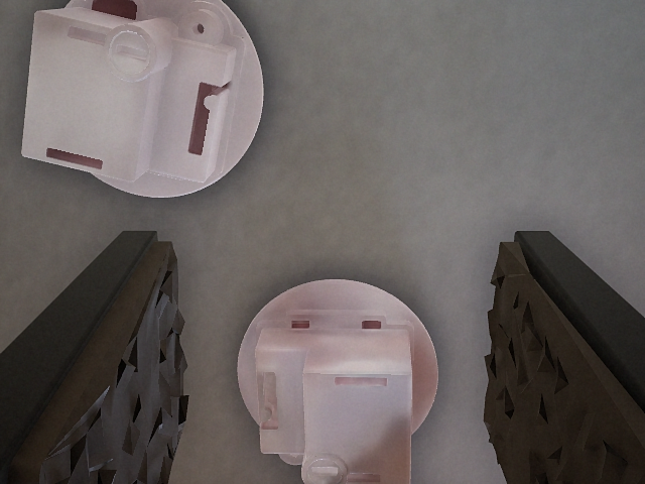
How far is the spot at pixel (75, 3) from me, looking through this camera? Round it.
10 cm

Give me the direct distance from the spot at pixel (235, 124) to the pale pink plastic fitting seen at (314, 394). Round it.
4 cm

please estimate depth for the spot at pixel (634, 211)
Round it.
11 cm

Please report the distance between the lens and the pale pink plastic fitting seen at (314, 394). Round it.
10 cm

